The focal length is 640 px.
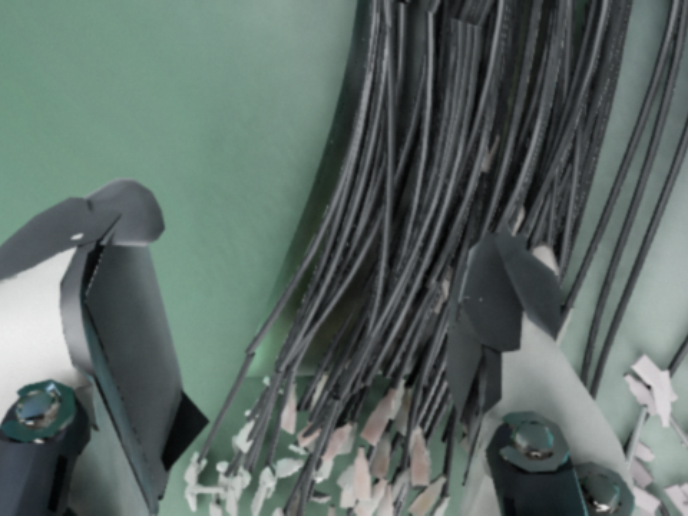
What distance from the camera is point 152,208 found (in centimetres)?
9.7

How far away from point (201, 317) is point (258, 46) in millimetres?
133

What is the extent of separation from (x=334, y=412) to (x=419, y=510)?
0.229 feet

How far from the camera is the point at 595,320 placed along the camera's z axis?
0.932ft

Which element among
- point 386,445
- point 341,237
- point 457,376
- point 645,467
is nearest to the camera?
point 457,376

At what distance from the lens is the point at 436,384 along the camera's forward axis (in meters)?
0.269

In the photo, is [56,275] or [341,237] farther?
[341,237]

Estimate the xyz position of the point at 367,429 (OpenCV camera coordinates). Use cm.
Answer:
(1.0, 7.1, 26.7)

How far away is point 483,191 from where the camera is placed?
236 mm

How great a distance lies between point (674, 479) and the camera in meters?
0.334

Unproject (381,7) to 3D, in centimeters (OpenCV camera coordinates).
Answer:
(1.2, -8.0, 20.6)

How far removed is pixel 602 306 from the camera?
0.279 m

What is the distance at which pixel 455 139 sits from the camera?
0.212m

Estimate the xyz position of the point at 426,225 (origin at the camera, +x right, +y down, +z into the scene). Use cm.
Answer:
(2.8, -1.1, 22.5)

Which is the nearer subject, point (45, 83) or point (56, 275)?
point (56, 275)

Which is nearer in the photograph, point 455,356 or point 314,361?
point 455,356

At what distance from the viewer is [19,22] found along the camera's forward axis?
24.4 cm

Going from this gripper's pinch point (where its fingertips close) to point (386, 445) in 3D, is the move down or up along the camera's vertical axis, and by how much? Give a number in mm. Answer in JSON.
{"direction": "down", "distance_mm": 85}

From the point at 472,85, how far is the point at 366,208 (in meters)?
0.056

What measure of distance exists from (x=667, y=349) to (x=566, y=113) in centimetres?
13.1

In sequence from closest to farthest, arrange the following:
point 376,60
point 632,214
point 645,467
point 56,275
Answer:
point 56,275
point 376,60
point 632,214
point 645,467

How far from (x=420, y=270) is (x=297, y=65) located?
0.091 metres

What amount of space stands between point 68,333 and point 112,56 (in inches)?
7.74

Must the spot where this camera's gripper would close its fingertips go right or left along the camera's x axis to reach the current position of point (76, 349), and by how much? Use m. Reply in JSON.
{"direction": "left", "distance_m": 0.029}

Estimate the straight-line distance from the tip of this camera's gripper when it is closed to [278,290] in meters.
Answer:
0.158

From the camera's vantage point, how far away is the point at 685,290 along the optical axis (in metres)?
0.279

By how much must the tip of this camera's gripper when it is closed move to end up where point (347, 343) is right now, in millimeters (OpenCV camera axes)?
(7, 35, 132)
